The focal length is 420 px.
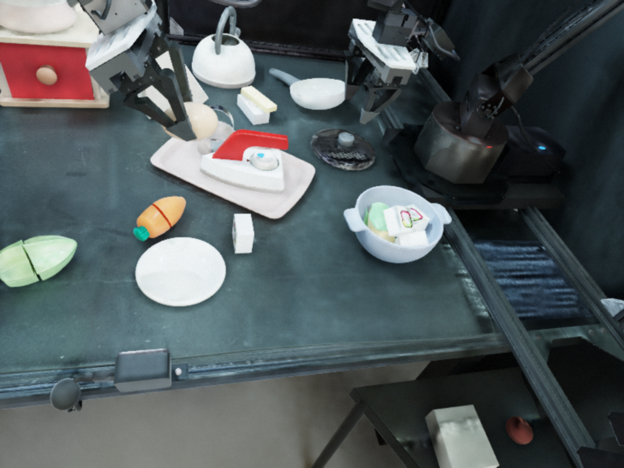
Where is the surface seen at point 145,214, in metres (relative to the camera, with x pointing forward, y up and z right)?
(0.505, 0.023, -0.199)

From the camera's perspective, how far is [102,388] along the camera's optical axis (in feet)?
1.290

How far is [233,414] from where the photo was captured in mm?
1136

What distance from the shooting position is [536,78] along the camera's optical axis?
76.0 cm

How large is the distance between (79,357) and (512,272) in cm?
56.3

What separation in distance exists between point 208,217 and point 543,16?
65.5 cm

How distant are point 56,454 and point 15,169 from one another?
77.4 cm

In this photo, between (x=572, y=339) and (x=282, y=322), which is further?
(x=572, y=339)

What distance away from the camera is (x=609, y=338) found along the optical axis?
564 mm

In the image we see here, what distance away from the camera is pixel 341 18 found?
3.115 ft

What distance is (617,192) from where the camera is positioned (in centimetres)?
61.9

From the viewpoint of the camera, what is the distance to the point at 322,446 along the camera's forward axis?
3.696 ft

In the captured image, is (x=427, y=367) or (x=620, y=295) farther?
(x=427, y=367)

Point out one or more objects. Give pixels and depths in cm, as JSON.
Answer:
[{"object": "white round dish", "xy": [200, 270], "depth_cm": 50.4}, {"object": "white frying pan", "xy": [318, 88], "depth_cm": 85.5}, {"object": "white kettle", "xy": [223, 63], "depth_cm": 78.0}]

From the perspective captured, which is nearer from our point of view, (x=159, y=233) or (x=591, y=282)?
(x=159, y=233)

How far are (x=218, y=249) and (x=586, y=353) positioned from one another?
0.587 metres

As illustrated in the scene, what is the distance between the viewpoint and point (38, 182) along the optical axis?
552 mm

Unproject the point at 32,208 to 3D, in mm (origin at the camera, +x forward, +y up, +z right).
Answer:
(521, 32, -345)
